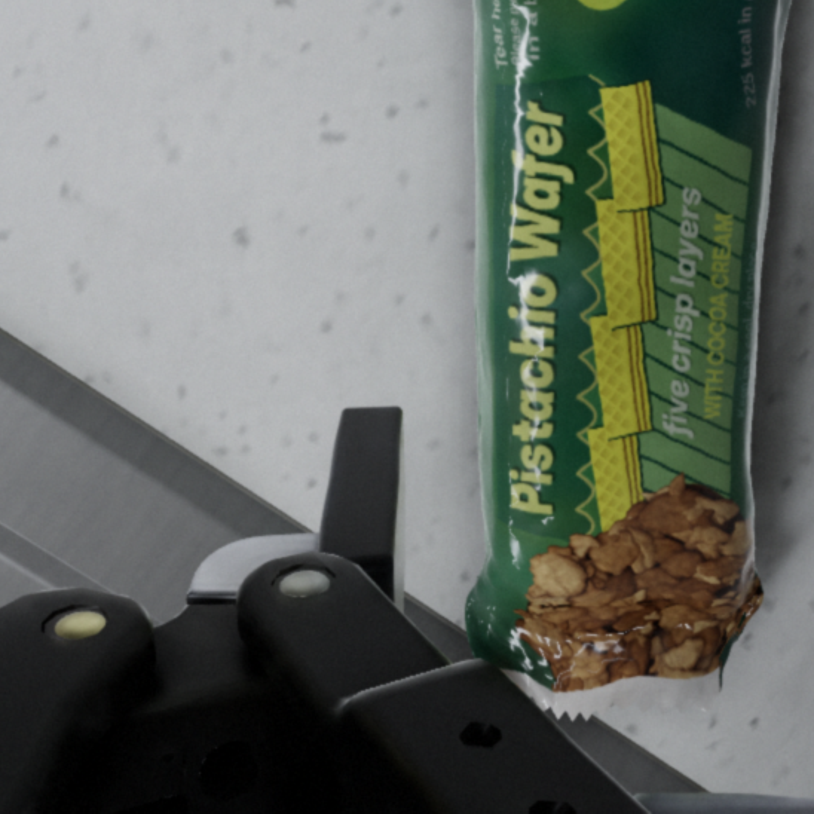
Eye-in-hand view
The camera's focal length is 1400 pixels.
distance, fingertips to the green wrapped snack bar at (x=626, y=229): 1.5 in
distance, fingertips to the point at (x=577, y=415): 1.3 in
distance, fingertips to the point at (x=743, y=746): 4.2 in
